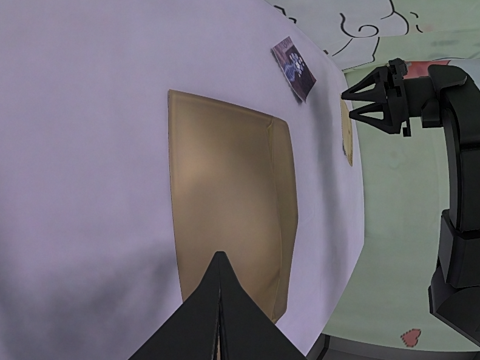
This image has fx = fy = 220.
Tool tip moves 4 centimeters along its heading. Still short of the spot at pixel (469, 227) afterwards? Reply YES or NO. NO
What is the fingertip distance to the spot at pixel (448, 225)? Tell me briefly. Around 31.7 centimeters, I'd say.
Advance the TCP 5.6 centimeters along its approach direction: would it remain short of the spot at pixel (468, 208)? Reply YES or NO. NO
